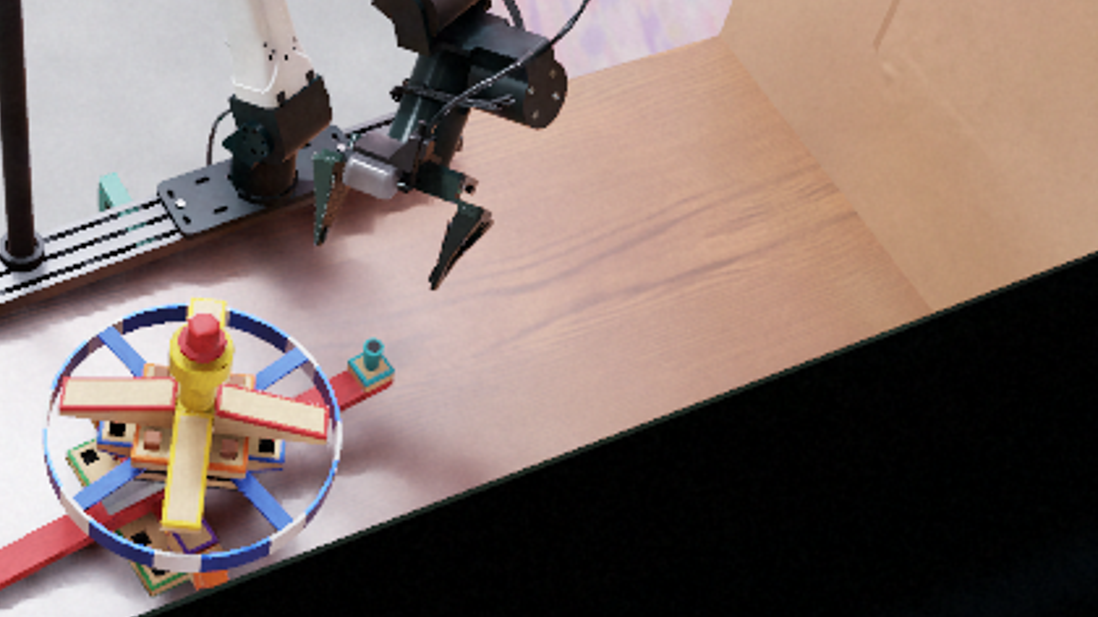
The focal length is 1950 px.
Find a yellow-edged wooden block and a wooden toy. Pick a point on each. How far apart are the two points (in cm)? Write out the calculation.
Yellow-edged wooden block: pixel (181, 495), depth ≈ 157.4 cm
Wooden toy: pixel (205, 356), depth ≈ 153.8 cm
Difference across the image ≈ 11.5 cm
Depth difference = 157.4 - 153.8 = 3.6 cm
Straight-line distance = sqrt(difference across the image^2 + depth difference^2) = sqrt(11.5^2 + 3.6^2) = 12.1 cm
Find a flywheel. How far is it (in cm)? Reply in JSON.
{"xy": [103, 335], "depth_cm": 169.0}
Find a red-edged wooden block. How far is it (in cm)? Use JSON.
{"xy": [139, 393], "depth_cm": 161.2}
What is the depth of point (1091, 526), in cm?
101.7
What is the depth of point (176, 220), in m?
1.86
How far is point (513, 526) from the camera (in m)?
0.64
